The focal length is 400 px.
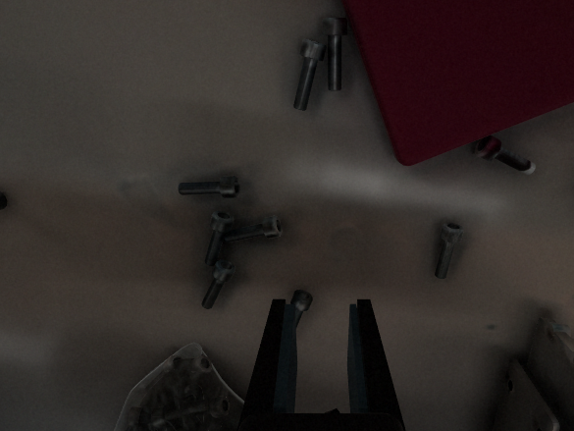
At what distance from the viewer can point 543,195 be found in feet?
0.566

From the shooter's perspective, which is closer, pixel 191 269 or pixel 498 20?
pixel 498 20

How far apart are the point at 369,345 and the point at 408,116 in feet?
0.304

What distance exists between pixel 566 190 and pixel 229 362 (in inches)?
7.19

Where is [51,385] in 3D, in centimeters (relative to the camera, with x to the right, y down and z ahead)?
(-12.7, 9.2, 22.6)

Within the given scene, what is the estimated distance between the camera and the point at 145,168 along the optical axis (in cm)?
18.8

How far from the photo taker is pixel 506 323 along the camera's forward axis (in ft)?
0.625

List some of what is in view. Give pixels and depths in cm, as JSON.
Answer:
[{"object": "bracket", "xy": [529, 416], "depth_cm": 17.1}, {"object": "single gray screw", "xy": [451, 230], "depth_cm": 17.1}]

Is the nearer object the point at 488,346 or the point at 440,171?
the point at 440,171

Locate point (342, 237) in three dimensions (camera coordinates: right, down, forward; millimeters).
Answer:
(26, 10, 187)

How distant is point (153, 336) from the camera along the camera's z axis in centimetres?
21.2

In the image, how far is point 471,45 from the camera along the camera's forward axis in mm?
149

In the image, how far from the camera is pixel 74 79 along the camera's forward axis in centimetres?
18.1

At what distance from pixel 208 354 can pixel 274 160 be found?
0.108 m

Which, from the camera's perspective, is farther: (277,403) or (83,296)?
(83,296)

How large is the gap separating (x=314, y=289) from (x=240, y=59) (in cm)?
10.7

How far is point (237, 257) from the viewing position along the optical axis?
19.5 centimetres

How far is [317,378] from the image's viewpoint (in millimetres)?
209
